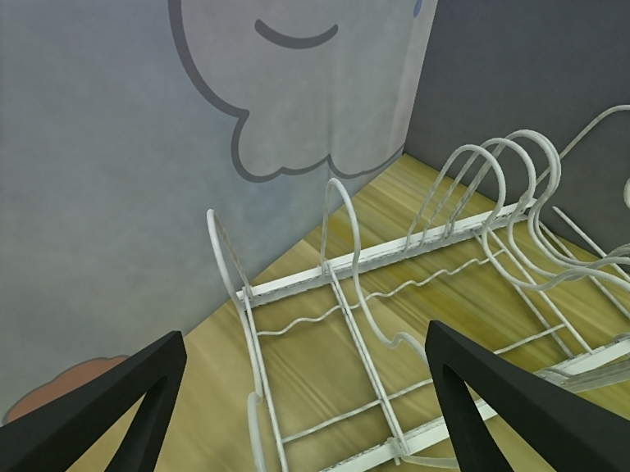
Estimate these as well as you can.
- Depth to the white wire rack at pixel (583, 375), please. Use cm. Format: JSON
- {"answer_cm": 22.5}
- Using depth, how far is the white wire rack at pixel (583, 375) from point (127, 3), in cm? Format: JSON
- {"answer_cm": 35.7}
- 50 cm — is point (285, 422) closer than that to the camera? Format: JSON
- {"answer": true}
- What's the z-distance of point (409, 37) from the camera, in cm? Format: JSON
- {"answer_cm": 31.0}
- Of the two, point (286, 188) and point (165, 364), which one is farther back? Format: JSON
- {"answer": "point (286, 188)"}
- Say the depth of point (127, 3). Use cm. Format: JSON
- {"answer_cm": 12.9}
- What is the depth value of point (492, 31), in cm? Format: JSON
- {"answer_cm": 29.8}
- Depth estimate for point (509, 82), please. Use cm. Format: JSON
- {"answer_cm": 31.7}
